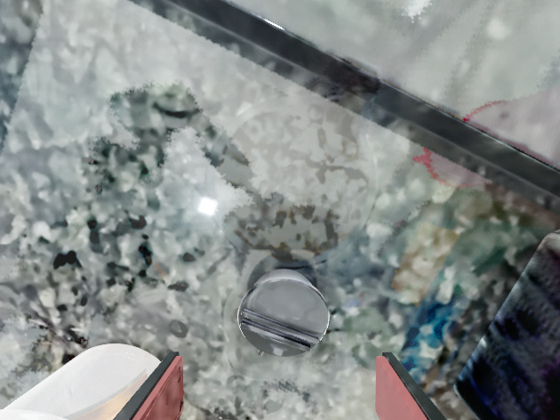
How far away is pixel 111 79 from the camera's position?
0.402ft

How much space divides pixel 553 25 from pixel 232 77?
0.155m

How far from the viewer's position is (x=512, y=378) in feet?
0.386

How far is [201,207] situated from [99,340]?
114mm

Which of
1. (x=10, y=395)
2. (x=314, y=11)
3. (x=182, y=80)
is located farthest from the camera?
(x=10, y=395)

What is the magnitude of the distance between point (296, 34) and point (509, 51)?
0.328 ft

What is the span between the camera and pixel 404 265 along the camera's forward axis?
13.5 cm

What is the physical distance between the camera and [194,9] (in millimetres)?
114

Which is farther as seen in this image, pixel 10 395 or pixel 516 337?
pixel 10 395

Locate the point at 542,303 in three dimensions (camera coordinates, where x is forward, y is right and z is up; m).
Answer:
(0.119, 0.149, -0.053)

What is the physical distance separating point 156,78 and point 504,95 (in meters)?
0.180

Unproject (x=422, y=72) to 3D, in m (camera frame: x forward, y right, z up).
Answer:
(0.100, 0.067, 0.065)

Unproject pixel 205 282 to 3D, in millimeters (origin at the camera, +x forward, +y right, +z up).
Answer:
(137, -48, -47)

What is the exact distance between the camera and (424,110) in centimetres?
10.8

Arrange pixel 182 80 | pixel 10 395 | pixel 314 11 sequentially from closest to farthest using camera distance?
pixel 314 11
pixel 182 80
pixel 10 395

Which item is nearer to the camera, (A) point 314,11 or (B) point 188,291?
(A) point 314,11

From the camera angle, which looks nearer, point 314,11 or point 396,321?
point 314,11

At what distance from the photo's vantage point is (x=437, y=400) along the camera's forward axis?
0.146 meters

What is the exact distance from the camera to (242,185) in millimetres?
129

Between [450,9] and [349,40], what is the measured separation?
4.7 cm

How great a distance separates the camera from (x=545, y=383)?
0.106 metres

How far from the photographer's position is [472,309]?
13.8 centimetres

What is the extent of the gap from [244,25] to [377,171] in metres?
0.105
